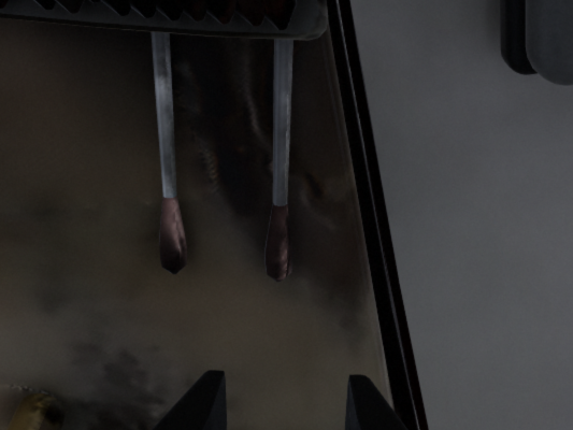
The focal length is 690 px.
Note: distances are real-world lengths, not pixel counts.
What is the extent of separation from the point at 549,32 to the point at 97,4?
2.091ft

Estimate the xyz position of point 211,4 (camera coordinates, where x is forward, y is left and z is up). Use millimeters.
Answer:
(105, 12, 32)

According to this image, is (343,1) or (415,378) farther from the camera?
(415,378)

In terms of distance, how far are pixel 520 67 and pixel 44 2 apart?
2.390 feet

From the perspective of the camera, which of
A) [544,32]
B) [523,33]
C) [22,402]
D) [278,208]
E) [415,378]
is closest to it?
[278,208]

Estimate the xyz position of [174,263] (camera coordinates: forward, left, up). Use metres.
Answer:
(0.154, 0.025, -0.011)

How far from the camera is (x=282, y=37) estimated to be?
0.113 metres

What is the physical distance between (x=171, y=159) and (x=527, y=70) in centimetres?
69.6

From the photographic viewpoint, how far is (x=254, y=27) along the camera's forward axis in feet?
0.365

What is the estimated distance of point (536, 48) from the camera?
0.685 m

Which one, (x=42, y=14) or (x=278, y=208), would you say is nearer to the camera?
(x=42, y=14)

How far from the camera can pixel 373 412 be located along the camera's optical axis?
0.312ft

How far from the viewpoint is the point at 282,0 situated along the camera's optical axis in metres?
0.104

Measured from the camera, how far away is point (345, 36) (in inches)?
6.65

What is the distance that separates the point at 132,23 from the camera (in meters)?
0.111

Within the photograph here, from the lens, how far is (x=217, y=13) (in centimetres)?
10.6

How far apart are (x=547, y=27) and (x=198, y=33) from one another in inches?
24.73
